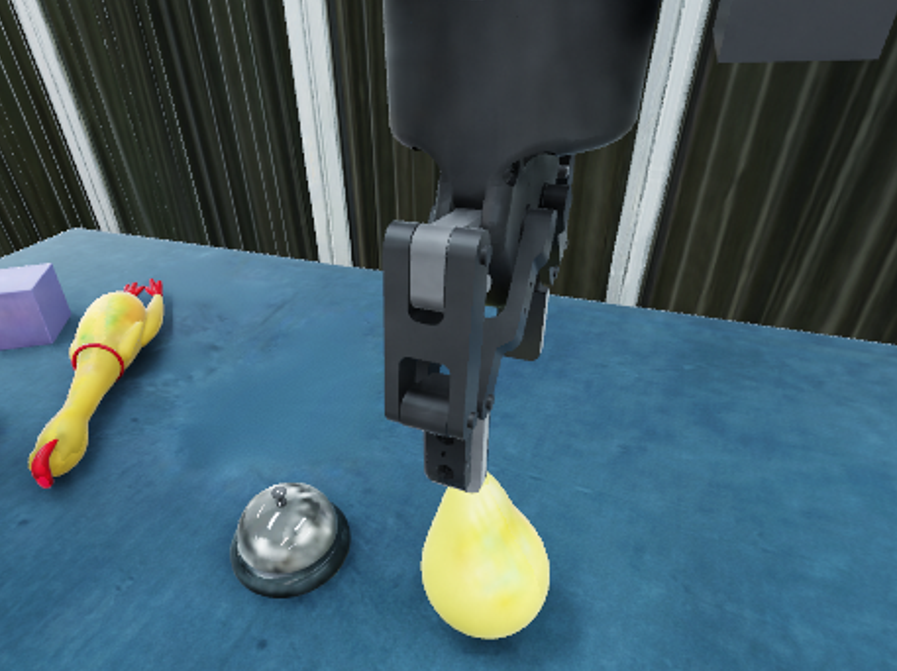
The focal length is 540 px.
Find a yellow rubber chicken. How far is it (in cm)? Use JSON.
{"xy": [112, 340], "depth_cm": 52.2}
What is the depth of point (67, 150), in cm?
109.8
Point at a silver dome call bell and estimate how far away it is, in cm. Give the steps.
Location: (305, 556)
Opposite edges: (244, 586), (329, 501)
Size in the image = √((329 − 244)² + (586 − 501)²) = 120 px
Actual size ≈ 7.3 cm
Depth = focal length × actual size ÷ size in the image = 540 × 7.3 ÷ 120 = 32.9 cm
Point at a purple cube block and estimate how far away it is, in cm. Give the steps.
Location: (8, 320)
Opposite edges: (11, 268), (20, 346)
Size in the image = √((20 − 11)² + (346 − 268)²) = 79 px
Actual size ≈ 9.2 cm
Depth = focal length × actual size ÷ size in the image = 540 × 9.2 ÷ 79 = 62.9 cm
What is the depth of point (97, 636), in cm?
32.1
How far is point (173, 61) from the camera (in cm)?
90.9
